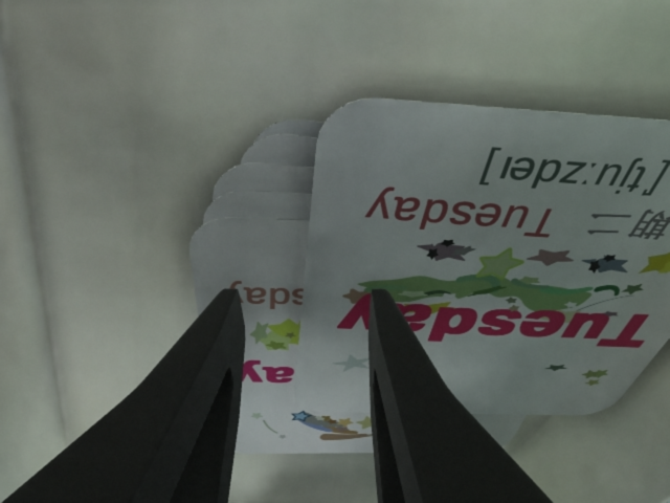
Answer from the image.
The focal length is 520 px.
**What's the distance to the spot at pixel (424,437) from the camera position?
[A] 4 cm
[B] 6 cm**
B

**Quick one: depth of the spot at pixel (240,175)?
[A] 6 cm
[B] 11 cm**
B

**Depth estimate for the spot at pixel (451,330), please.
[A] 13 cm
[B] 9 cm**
A

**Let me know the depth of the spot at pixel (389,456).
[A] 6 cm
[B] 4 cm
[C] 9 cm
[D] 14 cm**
C

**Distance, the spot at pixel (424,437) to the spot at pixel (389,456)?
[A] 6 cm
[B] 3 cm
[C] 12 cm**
B

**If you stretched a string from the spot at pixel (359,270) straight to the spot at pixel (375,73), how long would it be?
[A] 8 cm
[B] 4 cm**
B

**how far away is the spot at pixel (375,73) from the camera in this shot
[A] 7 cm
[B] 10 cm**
B

